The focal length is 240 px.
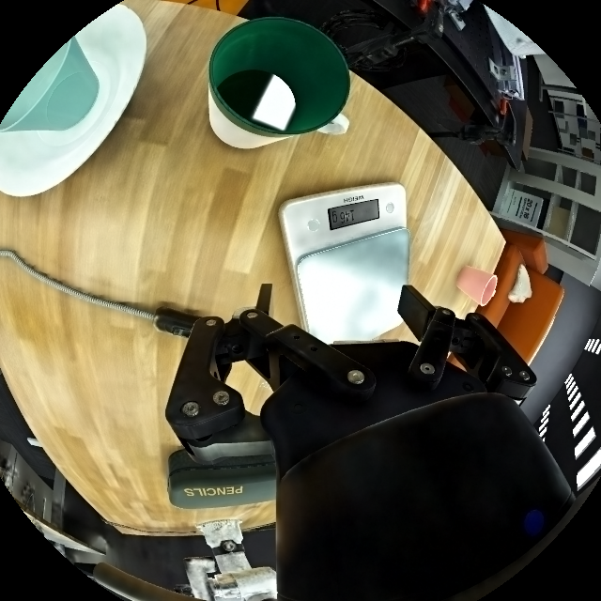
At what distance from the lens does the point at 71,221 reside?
0.135 meters

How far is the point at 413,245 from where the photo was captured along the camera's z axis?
0.994 feet

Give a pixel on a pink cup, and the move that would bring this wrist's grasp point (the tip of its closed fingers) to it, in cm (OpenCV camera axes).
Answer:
(476, 284), offset (28.5, -2.1, 17.7)

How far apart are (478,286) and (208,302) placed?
0.419m

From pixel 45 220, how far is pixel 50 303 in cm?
8.6

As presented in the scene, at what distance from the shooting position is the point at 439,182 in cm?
27.0

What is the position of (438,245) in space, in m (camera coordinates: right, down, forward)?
(0.214, -0.085, 0.325)

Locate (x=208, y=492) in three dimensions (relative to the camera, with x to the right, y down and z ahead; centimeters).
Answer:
(-15.1, 31.4, 28.4)

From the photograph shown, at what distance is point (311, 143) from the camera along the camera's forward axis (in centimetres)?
19.2

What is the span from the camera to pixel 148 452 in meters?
0.293

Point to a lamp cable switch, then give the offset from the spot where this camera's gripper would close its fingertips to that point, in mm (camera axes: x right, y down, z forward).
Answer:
(183, 328), offset (-135, 34, 40)

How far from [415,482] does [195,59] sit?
26.6 cm

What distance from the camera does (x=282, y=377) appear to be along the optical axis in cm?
9.3

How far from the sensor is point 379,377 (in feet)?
0.251

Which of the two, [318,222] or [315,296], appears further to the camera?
[315,296]

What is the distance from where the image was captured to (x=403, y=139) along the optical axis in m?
0.221

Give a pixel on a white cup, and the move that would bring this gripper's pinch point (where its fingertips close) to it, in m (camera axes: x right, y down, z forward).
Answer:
(260, 66), offset (-0.054, -0.162, -0.053)

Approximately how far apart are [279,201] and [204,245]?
80mm

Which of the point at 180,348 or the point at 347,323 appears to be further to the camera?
the point at 347,323

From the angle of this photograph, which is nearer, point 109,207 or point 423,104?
point 109,207
